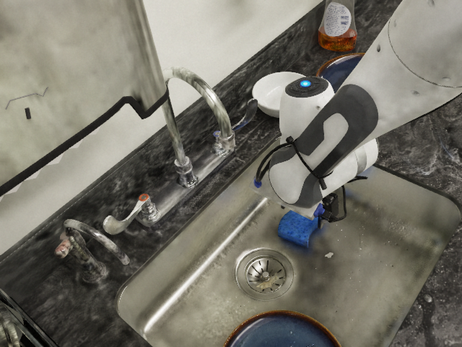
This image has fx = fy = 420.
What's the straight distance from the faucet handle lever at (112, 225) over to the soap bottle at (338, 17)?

approximately 757 millimeters

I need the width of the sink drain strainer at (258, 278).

approximately 80 millimeters

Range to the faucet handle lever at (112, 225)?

approximately 697 millimeters

